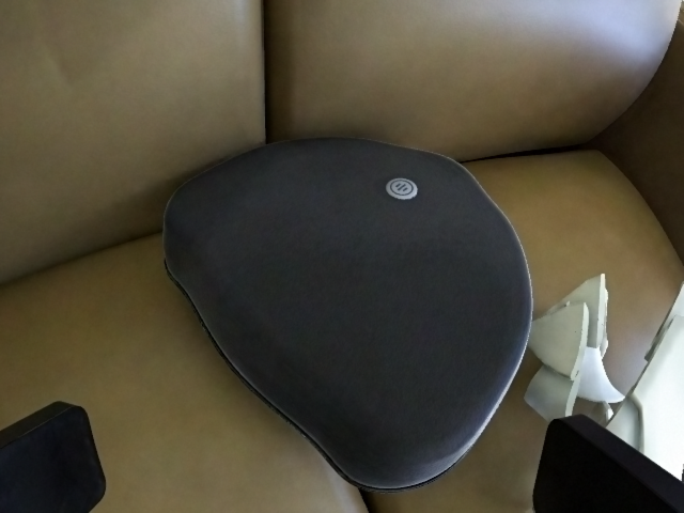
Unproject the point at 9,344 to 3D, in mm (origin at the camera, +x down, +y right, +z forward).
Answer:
(82, -308, 214)

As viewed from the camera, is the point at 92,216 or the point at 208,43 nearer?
the point at 208,43

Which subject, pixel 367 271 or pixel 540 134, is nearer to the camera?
pixel 367 271

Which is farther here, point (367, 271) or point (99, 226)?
point (99, 226)

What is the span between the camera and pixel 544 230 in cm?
33.4

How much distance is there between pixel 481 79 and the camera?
25.8cm

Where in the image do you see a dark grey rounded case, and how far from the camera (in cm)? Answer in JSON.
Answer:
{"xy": [384, 236], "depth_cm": 20.2}

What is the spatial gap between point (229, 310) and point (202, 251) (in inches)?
1.77

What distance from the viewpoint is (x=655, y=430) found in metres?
0.12

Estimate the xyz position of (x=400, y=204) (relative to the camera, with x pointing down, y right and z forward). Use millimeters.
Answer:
(-33, 37, 220)

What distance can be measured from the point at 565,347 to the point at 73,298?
0.39 m

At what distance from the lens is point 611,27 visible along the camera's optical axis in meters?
0.23

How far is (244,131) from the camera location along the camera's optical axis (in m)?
0.25

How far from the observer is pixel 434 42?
0.696 ft

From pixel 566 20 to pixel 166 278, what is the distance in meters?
0.42

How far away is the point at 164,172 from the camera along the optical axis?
0.803 feet

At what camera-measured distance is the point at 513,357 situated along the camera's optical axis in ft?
0.51

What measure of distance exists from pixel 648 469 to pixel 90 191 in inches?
12.29
